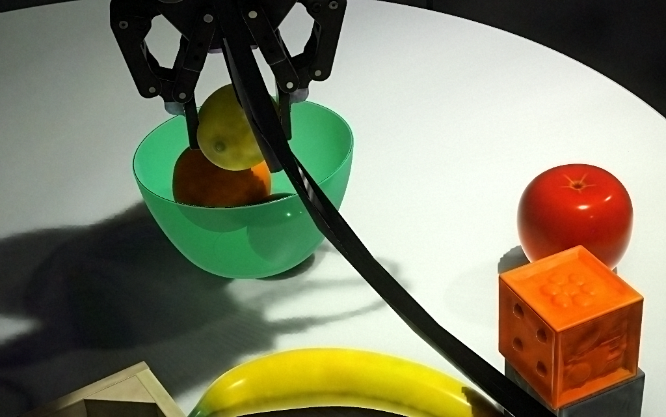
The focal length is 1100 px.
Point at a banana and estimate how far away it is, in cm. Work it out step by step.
Location: (433, 397)
Endpoints: (346, 348), (346, 406)
Size in pixels = 406 - 348 = 58 px
Physical size ≈ 3.3 cm
Distance from the camera = focal length · physical size / size in pixels = 1100 · 3.3 / 58 = 62.6 cm
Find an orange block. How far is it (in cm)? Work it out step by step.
Location: (562, 335)
Endpoints: (543, 258), (598, 391)
Size in pixels = √((598 - 543)² + (391 - 258)²) = 144 px
Physical size ≈ 7.5 cm
Distance from the camera = focal length · physical size / size in pixels = 1100 · 7.5 / 144 = 57.3 cm
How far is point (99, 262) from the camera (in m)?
0.804
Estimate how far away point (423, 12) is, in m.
1.140
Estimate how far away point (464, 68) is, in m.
1.024
